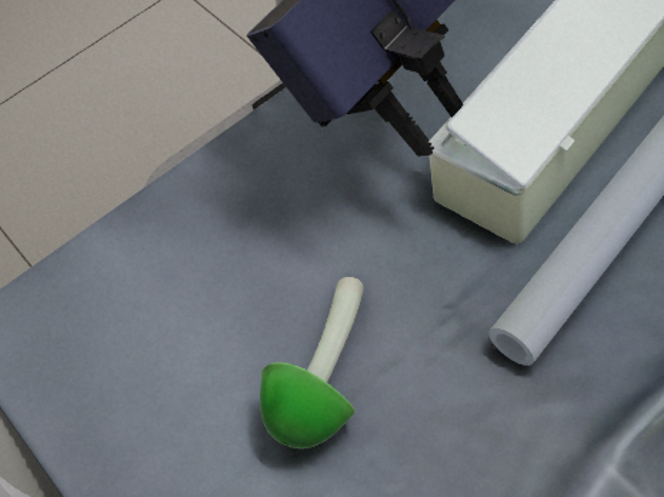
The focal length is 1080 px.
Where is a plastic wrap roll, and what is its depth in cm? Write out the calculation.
Pixel: (616, 203)
Opposite edges: (572, 227), (612, 259)
Size in pixels = sqrt((612 - 572)^2 + (259 - 227)^2) = 51 px
Physical size: about 3.9 cm
Depth = focal length * physical size / size in pixels = 1080 * 3.9 / 51 = 82.6 cm
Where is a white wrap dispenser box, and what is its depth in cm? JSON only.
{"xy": [551, 83], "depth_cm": 84.9}
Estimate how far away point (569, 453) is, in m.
0.770
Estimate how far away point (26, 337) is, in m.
0.905
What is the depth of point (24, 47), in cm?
224.3
